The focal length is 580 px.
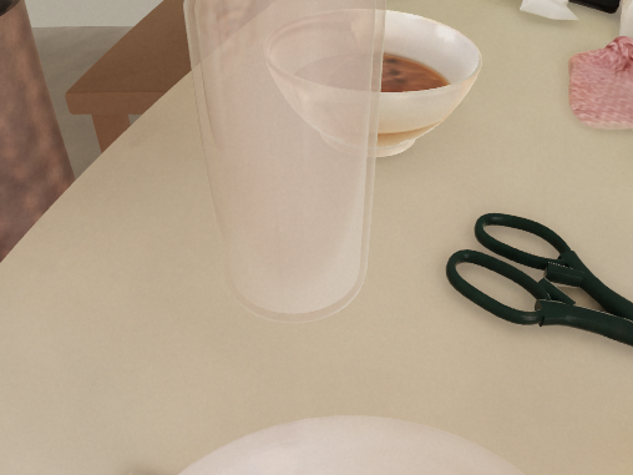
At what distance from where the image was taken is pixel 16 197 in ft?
1.58

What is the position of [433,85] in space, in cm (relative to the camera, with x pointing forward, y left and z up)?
(40.8, -8.4, 11.2)

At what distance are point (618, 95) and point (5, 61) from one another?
540mm

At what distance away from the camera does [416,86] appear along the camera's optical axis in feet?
1.33

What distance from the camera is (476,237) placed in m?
0.34

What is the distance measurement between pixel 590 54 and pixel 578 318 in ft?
1.29

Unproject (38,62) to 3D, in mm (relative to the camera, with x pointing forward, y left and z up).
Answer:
(473, 252, 166)

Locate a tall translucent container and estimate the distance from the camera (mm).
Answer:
(322, 8), 184 mm

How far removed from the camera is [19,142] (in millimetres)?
462

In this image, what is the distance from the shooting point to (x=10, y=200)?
478 millimetres

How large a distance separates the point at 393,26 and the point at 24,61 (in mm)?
310

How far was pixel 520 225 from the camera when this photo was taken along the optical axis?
0.34 m

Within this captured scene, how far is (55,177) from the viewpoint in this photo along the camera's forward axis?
51.9cm

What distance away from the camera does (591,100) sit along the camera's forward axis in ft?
1.56
